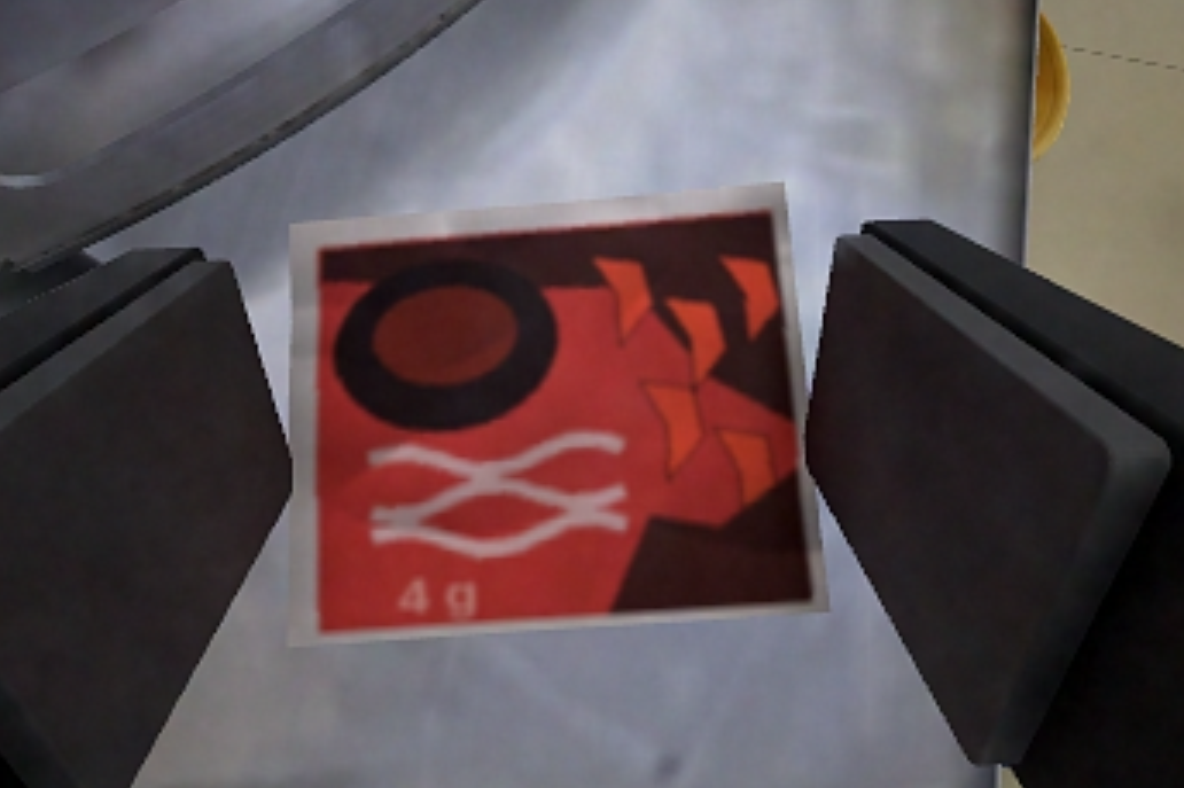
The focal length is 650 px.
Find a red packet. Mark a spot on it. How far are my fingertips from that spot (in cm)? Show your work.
Where the fingertips would meet: pixel (544, 367), depth ≈ 6.8 cm
Red packet: pixel (476, 490), depth ≈ 7.1 cm
Forward = object depth − fingertip depth = 7.1 − 6.8 = 0.3 cm
Right of the fingertips ≈ -0.8 cm
Down from the fingertips ≈ 1.3 cm
Distance = √(forward² + right² + down²) = √(0.3² + (-0.8)² + 1.3²) = 1.6 cm
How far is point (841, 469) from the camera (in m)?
0.064
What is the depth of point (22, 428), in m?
0.037
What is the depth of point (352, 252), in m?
0.077
